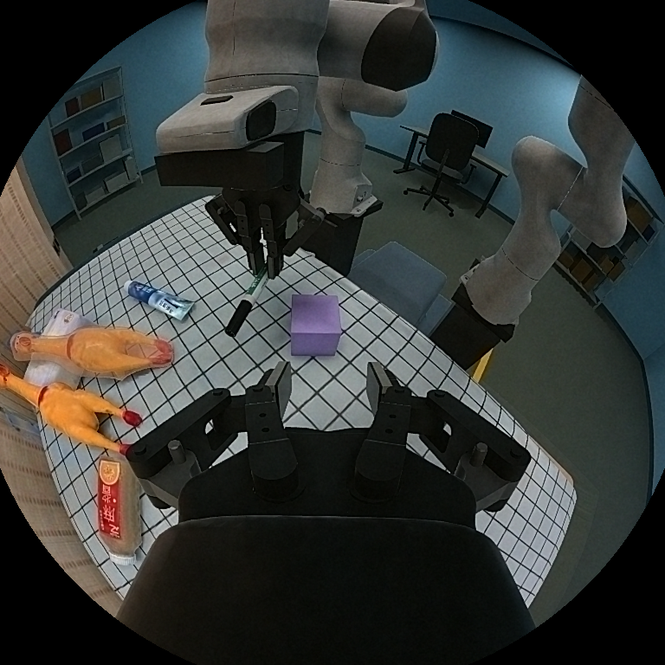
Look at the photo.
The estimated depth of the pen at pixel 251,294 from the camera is 26 cm.
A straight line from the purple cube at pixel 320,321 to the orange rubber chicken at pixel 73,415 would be 41 cm long.
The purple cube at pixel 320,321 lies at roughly 35 cm from the camera.
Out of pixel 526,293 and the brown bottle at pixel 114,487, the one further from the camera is pixel 526,293.
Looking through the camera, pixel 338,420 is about 34 cm away.
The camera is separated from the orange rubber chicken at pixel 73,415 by 20 cm.
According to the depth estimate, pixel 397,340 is 44 cm from the camera.
